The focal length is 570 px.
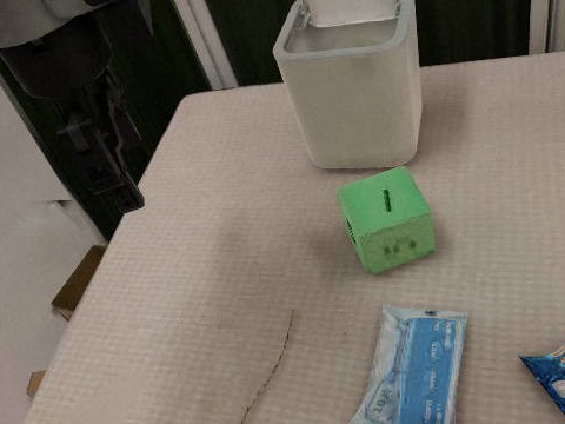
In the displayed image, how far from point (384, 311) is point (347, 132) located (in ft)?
0.697

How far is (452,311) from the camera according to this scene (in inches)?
20.66

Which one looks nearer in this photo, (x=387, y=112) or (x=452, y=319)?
(x=452, y=319)

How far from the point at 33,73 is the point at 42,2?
0.182 feet

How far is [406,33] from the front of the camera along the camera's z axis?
1.856 feet

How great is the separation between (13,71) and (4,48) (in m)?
0.022

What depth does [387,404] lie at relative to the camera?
47.0 centimetres

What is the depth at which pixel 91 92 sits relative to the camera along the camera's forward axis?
0.445 meters

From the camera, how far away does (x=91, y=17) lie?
0.417 metres

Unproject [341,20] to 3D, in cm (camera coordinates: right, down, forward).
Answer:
(7.0, -22.4, 66.7)

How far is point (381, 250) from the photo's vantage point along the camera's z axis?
55.6 centimetres

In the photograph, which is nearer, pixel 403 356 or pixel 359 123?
pixel 403 356

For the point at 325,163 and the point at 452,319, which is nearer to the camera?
the point at 452,319

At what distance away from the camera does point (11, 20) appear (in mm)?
371

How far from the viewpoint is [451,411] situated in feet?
1.499

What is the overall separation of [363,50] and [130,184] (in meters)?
0.263

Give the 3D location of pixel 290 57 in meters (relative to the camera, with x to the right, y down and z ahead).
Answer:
(0.008, -0.160, 0.590)
